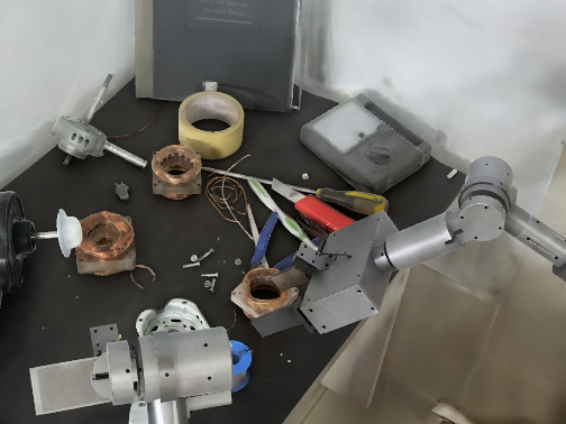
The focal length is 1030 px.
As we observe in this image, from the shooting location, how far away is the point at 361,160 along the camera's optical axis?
1548 millimetres

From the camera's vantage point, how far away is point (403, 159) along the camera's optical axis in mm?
1557

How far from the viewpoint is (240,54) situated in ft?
5.251

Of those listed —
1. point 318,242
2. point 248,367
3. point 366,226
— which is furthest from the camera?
point 318,242

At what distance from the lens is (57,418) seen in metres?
1.273

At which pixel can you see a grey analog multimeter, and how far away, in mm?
(389, 150), 1563 mm

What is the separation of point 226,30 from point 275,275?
0.450 meters

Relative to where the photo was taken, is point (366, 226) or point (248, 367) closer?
point (366, 226)

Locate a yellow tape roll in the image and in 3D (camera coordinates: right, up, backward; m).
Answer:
[222, 112], at (-0.093, 0.154, -1.612)

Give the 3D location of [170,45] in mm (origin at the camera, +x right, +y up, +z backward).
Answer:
(-172, 255, -1595)

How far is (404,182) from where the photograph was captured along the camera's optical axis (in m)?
1.575

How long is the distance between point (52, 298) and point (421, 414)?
99.0 centimetres

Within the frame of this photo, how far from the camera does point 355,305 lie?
115.5cm

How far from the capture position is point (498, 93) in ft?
5.019

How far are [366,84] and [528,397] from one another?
71.2 centimetres

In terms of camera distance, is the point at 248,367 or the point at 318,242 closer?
the point at 248,367

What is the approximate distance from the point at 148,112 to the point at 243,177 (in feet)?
0.653

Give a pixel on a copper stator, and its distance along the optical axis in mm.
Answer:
(113, 249), 1380 mm

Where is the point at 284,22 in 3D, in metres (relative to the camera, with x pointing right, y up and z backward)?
(0.003, 0.287, -1.573)

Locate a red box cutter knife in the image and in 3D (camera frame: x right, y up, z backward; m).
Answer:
(303, 204), at (0.030, 0.011, -1.508)

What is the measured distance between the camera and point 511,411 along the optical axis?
2.012 m
